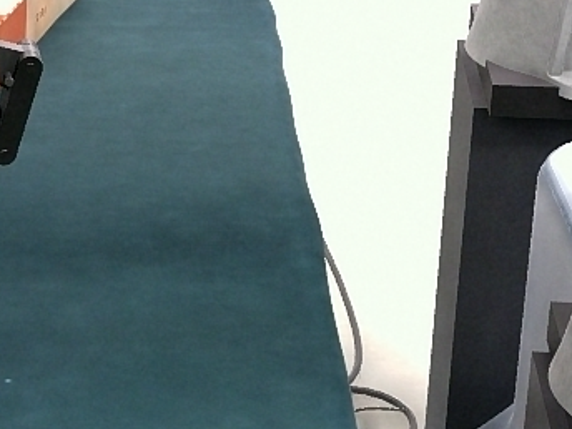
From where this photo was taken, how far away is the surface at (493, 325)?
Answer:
approximately 1.59 m
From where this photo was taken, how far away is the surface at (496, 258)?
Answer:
approximately 1.57 m
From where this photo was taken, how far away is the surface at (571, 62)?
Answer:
approximately 1.50 m
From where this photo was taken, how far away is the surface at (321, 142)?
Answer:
approximately 3.35 m
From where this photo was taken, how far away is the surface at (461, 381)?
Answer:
approximately 1.61 m
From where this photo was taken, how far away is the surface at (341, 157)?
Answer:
approximately 3.30 m
